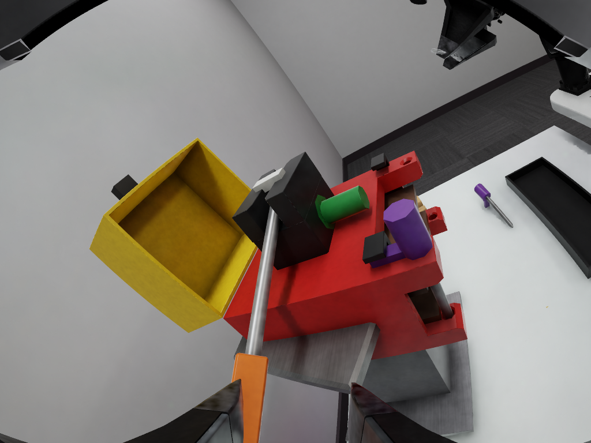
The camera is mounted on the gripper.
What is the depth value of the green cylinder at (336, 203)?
The green cylinder at (336, 203) lies at roughly 7.9 in from the camera.

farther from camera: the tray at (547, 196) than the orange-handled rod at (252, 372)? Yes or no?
yes

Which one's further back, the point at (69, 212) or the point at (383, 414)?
Given the point at (69, 212) and the point at (383, 414), the farther one from the lens is the point at (69, 212).

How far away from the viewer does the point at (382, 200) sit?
In camera coordinates, the point at (382, 200) has a depth of 8.9 in.

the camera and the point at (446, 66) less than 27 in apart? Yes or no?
yes

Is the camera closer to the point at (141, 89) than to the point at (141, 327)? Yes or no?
no

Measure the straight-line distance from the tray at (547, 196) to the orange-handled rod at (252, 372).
In the real scene, the tray at (547, 196) and the orange-handled rod at (252, 372) are separated by 18.4 in, point to point.

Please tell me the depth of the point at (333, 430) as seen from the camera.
The point at (333, 430) sits 33.2 in from the camera.

